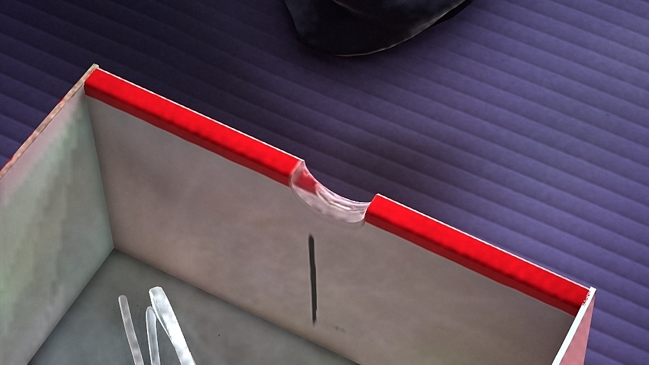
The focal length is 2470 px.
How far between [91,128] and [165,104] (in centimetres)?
4.0

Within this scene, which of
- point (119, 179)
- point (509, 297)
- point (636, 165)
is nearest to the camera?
point (509, 297)

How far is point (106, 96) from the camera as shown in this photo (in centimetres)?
88.9

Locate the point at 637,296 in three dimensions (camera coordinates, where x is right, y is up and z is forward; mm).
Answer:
(122, -44, 960)

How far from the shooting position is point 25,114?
101.6 centimetres

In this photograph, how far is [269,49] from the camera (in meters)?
1.037

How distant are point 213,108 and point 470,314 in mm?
193

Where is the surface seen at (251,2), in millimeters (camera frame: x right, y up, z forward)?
(-31, 77, 1052)

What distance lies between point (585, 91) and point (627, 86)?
0.018 m

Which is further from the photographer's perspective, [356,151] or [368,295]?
[356,151]

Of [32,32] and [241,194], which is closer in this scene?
[241,194]

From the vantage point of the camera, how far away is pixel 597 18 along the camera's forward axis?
1043 millimetres

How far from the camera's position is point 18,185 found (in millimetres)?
880

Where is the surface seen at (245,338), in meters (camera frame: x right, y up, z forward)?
(-0.030, -0.060, 0.947)

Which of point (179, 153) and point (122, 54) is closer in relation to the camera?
point (179, 153)

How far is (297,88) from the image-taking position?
1024mm

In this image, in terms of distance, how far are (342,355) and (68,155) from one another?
0.430ft

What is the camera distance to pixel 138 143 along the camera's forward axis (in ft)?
2.960

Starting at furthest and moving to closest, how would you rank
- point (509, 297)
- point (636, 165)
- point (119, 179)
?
point (636, 165)
point (119, 179)
point (509, 297)

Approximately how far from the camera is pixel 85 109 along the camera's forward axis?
2.958 feet

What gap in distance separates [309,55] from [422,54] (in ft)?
0.155

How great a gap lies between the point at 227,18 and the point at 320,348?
0.567ft

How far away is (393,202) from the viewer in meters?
0.858
